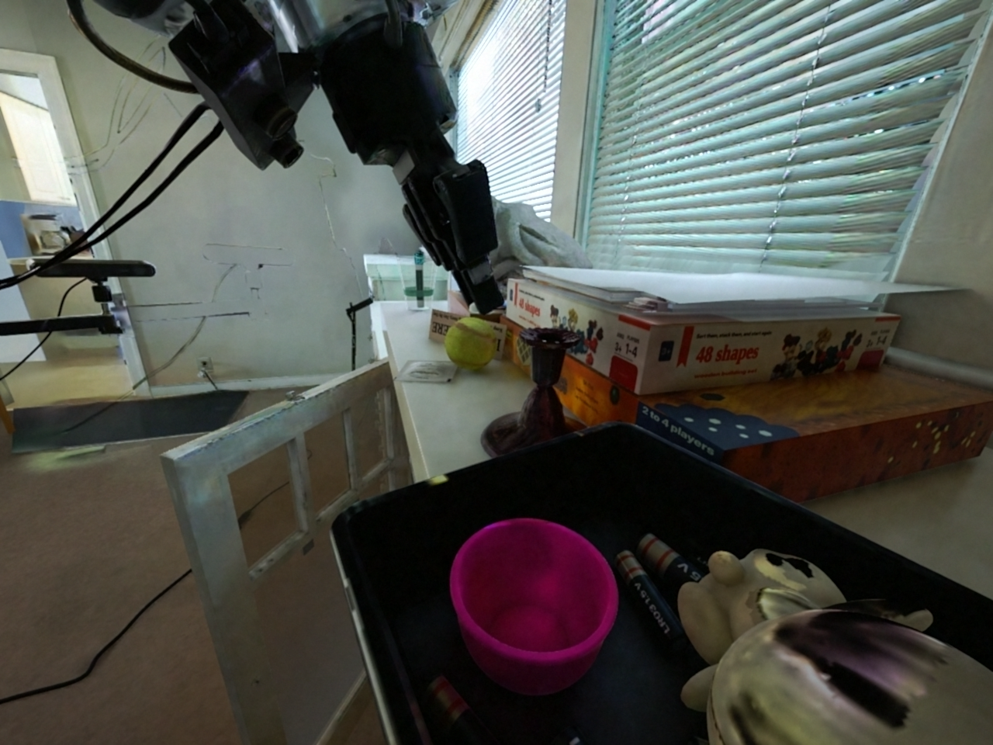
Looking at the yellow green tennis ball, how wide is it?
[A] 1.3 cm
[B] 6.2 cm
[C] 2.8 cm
[B]
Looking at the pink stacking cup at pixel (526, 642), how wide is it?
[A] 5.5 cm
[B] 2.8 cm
[A]
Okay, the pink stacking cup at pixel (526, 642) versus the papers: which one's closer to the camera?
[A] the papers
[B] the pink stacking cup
[B]
